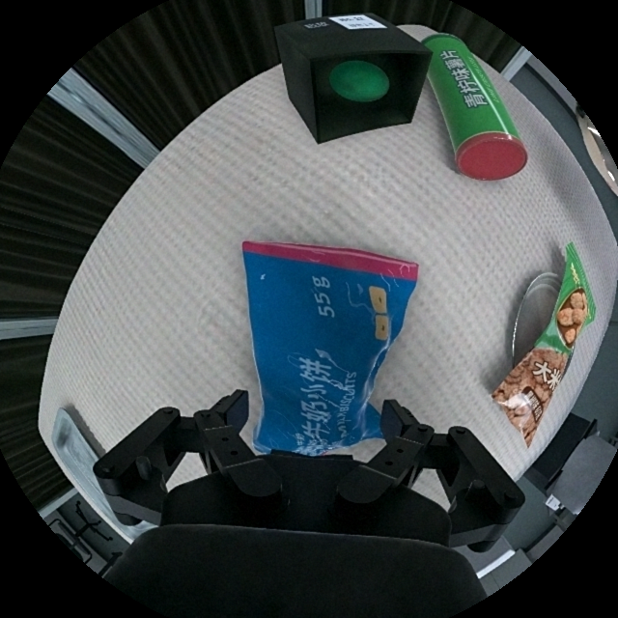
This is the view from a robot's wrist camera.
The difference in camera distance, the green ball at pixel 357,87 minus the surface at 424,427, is 2.0 in.
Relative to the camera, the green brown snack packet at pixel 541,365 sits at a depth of 5.1 in.
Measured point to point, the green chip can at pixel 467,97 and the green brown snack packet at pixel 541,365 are 9.7 in apart.
